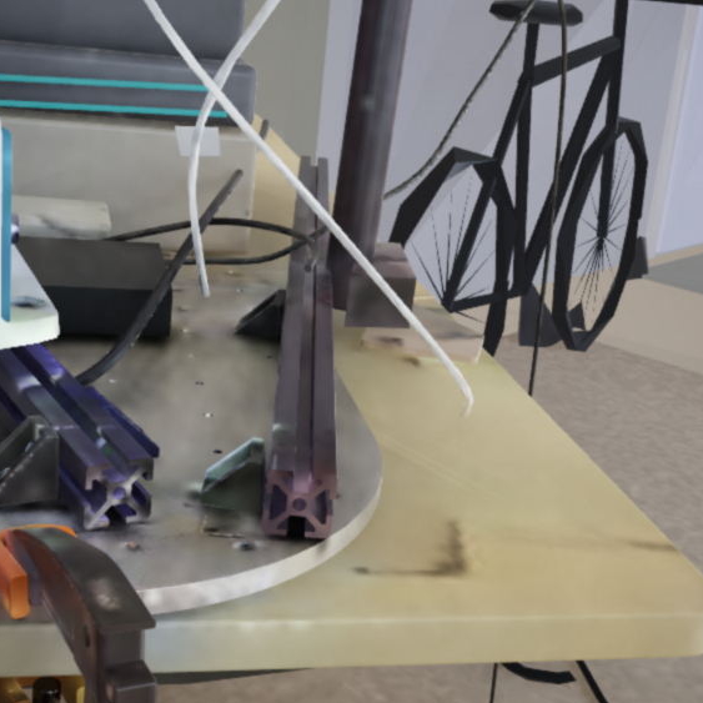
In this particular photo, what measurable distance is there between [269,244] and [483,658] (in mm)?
521

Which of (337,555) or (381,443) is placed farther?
(381,443)

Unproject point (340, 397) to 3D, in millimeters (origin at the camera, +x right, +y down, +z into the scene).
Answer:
(-5, 22, 583)

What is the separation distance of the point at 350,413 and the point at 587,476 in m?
0.113

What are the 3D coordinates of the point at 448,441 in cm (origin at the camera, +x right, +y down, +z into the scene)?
(4.7, 4.3, 57.9)

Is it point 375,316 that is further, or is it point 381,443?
point 375,316

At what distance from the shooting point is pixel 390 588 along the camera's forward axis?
1.441 ft

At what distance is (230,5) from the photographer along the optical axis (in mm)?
799

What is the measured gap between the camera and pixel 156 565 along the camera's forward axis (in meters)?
0.412

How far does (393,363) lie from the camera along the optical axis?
677 millimetres

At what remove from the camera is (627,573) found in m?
0.472

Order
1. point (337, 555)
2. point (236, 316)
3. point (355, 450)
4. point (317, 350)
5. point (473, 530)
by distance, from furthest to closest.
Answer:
point (236, 316)
point (317, 350)
point (355, 450)
point (473, 530)
point (337, 555)

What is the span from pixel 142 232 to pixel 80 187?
0.090 metres

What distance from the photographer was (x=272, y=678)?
173.3cm

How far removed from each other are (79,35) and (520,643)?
20.76 inches

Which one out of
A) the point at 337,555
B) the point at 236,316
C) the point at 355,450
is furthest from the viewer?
the point at 236,316

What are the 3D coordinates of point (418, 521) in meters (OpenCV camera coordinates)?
(0.027, 0.069, 0.494)

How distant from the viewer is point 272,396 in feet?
1.885

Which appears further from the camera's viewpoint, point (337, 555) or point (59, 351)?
point (59, 351)

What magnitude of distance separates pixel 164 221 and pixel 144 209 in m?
0.015

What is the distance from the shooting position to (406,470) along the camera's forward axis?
1.775 feet

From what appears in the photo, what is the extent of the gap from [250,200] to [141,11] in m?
0.141

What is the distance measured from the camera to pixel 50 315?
0.491m
